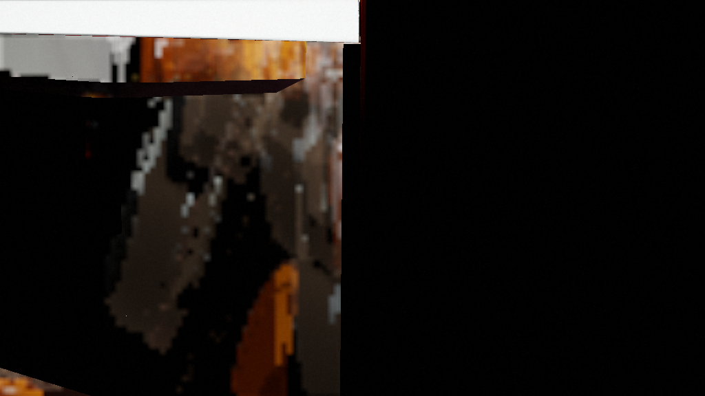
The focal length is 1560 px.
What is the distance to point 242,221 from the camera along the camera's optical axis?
86.83 inches

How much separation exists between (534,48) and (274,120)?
108.7 centimetres

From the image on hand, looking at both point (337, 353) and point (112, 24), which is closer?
point (112, 24)

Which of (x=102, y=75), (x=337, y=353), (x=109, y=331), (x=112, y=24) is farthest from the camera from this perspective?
(x=109, y=331)

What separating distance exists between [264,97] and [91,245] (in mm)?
485

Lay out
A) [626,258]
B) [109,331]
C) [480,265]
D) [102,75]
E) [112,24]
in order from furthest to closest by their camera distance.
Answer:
1. [109,331]
2. [102,75]
3. [112,24]
4. [480,265]
5. [626,258]

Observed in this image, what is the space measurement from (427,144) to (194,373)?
1.224 meters

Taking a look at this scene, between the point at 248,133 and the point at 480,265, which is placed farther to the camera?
the point at 248,133

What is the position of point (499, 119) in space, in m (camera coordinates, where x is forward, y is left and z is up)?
(1.108, -0.104, 0.055)

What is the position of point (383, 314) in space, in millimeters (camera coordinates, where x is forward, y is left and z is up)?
(1206, -24, -90)

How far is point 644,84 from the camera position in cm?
101.7

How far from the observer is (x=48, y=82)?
1843 millimetres

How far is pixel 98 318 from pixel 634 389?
1555 mm

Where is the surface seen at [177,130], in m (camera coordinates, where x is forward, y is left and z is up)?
(2.297, 0.257, 0.099)

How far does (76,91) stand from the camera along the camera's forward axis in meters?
1.831

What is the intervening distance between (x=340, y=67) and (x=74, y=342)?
772 mm

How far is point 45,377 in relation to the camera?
2.601m

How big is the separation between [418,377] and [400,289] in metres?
0.069

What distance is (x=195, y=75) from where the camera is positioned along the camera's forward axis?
5.883 feet

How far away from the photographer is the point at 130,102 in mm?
2376

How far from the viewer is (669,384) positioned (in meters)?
1.020

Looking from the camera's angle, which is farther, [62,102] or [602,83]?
[62,102]

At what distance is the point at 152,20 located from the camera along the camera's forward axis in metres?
1.388
